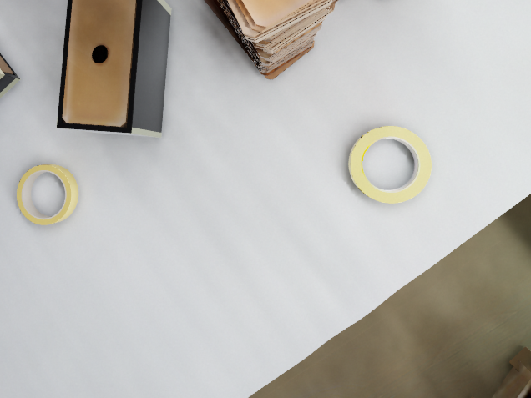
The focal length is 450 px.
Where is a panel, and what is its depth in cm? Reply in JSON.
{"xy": [95, 90], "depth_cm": 60.6}
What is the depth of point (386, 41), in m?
0.670
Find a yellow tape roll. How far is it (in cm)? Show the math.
Location: (21, 199)
Endpoints: (16, 194), (78, 194)
Apparent size = 78 - 16 = 62 px
True size: about 10.2 cm
Distance from the camera = focal length * true size / apparent size = 450 * 10.2 / 62 = 74.0 cm
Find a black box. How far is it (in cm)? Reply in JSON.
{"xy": [147, 83], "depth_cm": 64.2}
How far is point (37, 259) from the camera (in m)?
0.753
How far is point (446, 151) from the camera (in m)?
0.649
